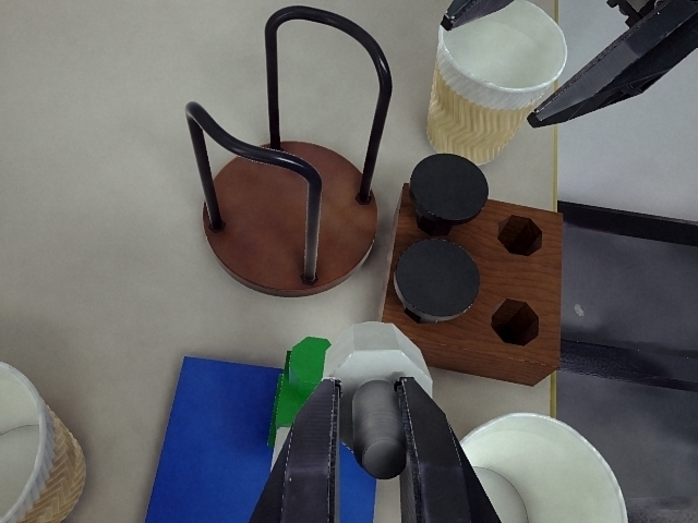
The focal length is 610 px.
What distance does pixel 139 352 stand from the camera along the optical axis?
332 mm

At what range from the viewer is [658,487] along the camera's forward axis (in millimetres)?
1090

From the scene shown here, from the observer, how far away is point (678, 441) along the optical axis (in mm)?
1129

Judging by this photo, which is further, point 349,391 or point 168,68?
point 168,68

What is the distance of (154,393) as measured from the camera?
323mm

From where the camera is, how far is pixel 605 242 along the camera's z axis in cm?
130.5

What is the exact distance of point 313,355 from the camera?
0.759 feet

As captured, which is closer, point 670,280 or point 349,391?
point 349,391

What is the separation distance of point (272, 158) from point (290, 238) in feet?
0.384

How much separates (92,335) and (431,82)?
10.92 inches

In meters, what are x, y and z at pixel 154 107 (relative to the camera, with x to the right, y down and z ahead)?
(-0.128, -0.101, 0.404)

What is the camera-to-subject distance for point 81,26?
0.429m

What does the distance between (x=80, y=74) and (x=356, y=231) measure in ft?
0.715

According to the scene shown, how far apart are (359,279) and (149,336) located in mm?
122

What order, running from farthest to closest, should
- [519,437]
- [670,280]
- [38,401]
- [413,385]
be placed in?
[670,280] > [519,437] > [38,401] > [413,385]

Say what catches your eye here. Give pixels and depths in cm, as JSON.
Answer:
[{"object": "wire holder", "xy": [290, 241], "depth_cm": 35.8}, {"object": "black flat-topped peg", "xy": [450, 195], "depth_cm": 30.7}]

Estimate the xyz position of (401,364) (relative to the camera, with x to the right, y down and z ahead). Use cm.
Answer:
(1.0, 2.0, 12.2)

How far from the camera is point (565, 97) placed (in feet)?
0.554
